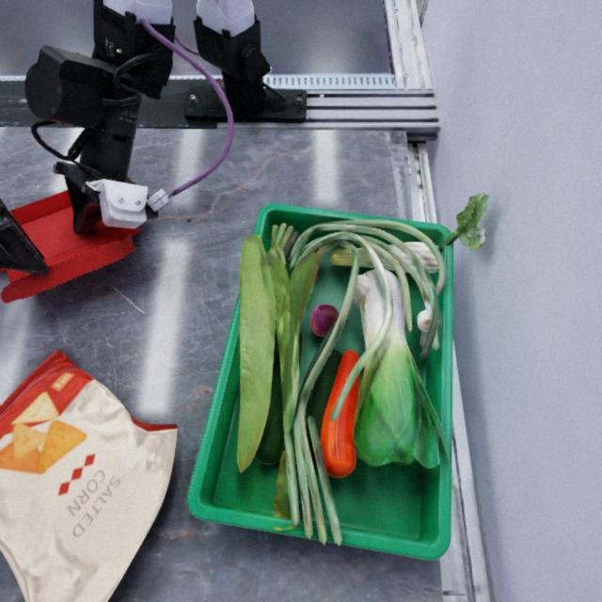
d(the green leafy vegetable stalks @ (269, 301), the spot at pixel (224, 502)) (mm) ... 218
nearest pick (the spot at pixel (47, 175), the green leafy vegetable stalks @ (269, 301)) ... green leafy vegetable stalks @ (269, 301)
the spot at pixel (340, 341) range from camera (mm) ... 542
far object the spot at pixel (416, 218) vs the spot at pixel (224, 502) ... spot at pixel (416, 218)
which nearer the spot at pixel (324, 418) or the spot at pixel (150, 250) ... spot at pixel (324, 418)
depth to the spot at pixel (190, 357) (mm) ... 536
